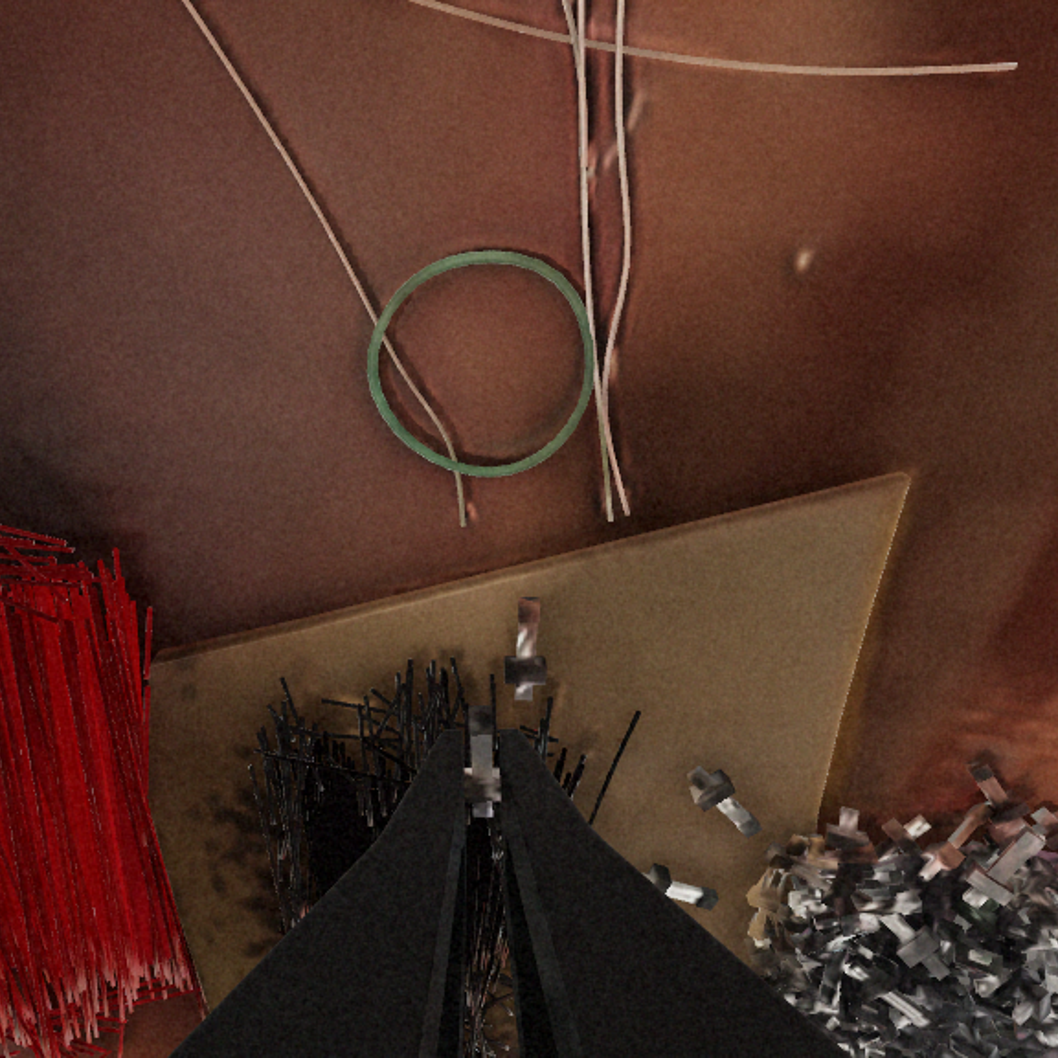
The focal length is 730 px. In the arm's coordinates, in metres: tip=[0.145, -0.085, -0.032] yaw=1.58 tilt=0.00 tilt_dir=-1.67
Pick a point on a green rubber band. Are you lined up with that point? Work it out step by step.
Green rubber band: at (568, 287)
Spot straight below the gripper: (478, 678)
Offset right in the picture ≈ 0.014 m
Offset up in the picture ≈ 0.066 m
Picture right, in the arm's axes = (cos(yaw), sin(yaw)) = (cos(1.58), sin(1.58)) = (-0.009, 1.000)
Picture up, in the arm's axes = (-sin(yaw), cos(yaw)) = (-1.000, -0.009)
Move = offset right · picture right + offset up · picture up = 0.014 · (-0.009, 1.000) + 0.066 · (-1.000, -0.009) = (-0.066, 0.013) m
Goal = tip + move = (0.145, -0.085) + (-0.066, 0.013) = (0.079, -0.072) m
Distance to move = √((-0.066)² + 0.013²) = 0.067 m
Lined up (within 0.02 m)? 0.067 ≥ 0.02, so no
